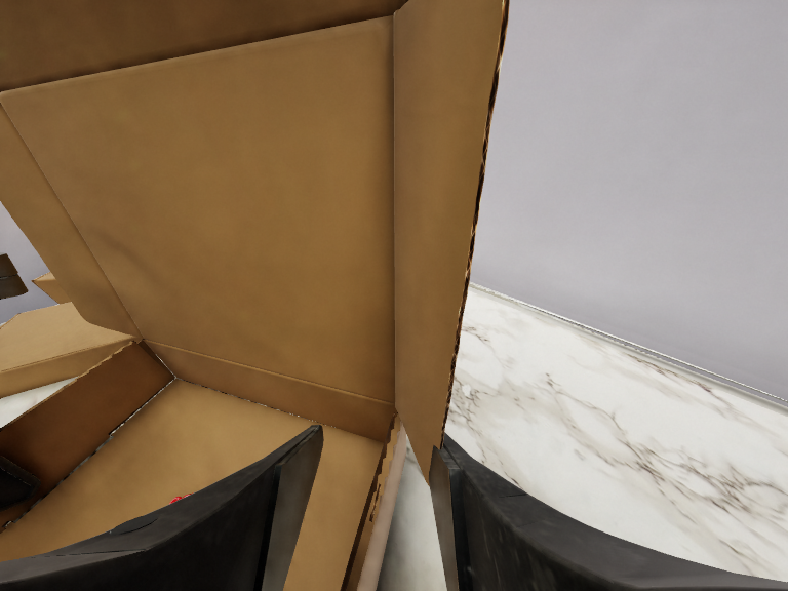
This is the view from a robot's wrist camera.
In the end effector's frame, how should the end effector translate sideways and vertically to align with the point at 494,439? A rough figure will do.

right by 9 cm, down by 9 cm

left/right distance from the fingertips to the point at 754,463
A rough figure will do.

right by 27 cm

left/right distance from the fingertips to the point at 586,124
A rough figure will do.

right by 18 cm

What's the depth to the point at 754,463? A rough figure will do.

17 cm

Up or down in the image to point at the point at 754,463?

down

